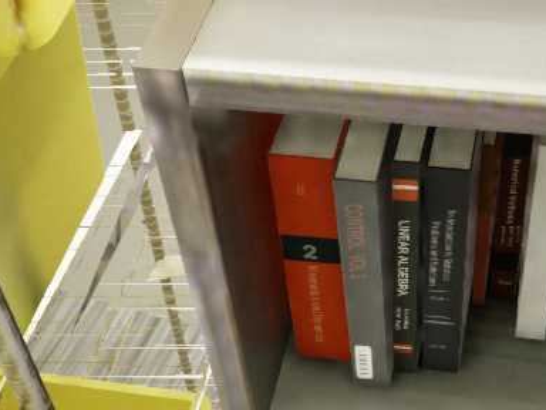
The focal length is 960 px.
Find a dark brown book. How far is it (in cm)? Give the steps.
Pixel: (518, 144)
Edges: (496, 213), (524, 217)
Apparent size = √((524 − 496)² + (217 − 213)²) = 28 px
Actual size ≈ 2.2 cm
Depth = focal length × actual size / apparent size = 960 × 2.2 / 28 = 75.4 cm
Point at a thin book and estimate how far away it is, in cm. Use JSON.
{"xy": [488, 148], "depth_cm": 71.3}
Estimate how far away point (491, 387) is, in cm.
78.7
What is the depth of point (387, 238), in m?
0.697
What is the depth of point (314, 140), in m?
0.663
